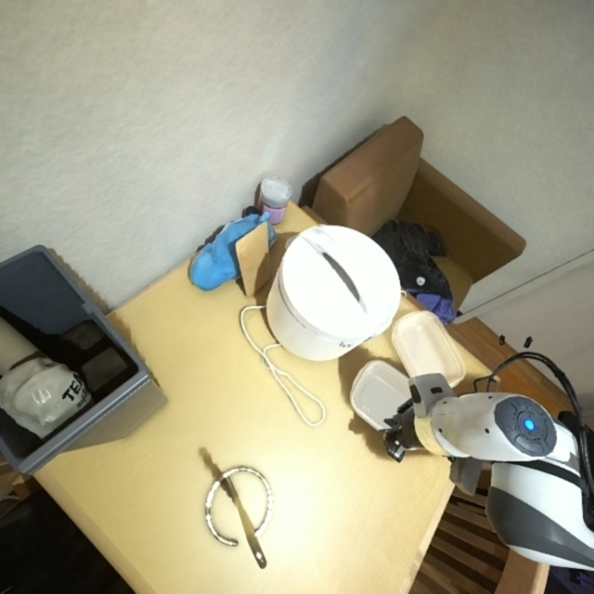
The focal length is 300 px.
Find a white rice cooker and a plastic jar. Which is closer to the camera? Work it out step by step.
White rice cooker: pixel (305, 308), depth ≈ 57.0 cm
Plastic jar: pixel (277, 198), depth ≈ 83.0 cm
Compare the depths: 57.0 < 83.0
Closer to the camera: white rice cooker
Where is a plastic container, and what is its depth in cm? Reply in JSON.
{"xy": [430, 337], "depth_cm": 86.5}
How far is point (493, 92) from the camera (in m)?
1.089
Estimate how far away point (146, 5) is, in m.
0.354
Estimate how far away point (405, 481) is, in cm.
71.2
